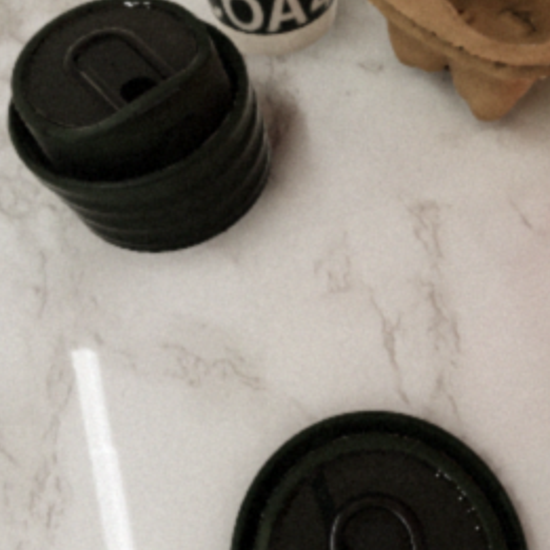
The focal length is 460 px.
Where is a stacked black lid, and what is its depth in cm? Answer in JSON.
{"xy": [167, 68], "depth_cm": 15.8}
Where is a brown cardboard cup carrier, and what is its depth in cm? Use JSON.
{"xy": [470, 79], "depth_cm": 18.5}
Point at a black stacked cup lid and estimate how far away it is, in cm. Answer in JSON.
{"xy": [167, 243], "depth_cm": 18.6}
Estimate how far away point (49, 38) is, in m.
0.17
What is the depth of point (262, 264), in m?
0.19
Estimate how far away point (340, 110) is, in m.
0.21
